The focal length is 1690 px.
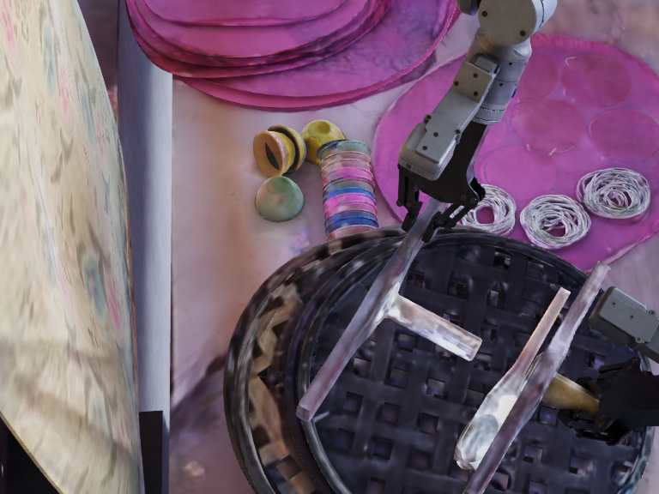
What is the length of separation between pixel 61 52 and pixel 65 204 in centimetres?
16.0

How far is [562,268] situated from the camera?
180.0 centimetres

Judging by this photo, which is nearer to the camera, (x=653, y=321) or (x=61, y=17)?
(x=653, y=321)

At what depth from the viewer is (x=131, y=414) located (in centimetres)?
173.8

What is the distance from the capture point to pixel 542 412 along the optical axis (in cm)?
172.5

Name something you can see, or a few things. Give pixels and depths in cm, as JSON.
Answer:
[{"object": "press plunger", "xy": [374, 304], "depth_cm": 166.2}, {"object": "pink mat", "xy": [401, 36], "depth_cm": 211.6}, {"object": "noodle swirl", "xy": [631, 177], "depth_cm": 196.0}]

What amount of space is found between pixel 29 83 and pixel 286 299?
415mm

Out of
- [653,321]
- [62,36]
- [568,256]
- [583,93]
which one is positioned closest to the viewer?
[653,321]

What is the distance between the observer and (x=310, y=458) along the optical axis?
1673 millimetres

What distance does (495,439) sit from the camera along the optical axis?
1.61 meters

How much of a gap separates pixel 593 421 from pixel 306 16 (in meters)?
0.73

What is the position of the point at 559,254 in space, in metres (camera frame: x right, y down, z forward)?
(0.260, 0.008, 1.907)

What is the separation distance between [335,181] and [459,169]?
279 mm

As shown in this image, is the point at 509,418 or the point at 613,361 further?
the point at 613,361

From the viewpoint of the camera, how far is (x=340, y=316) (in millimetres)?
1750

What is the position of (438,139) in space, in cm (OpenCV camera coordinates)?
(10.0, -9.9, 155.4)

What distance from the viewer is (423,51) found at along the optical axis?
2.10 m

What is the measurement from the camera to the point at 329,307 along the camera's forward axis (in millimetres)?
1750
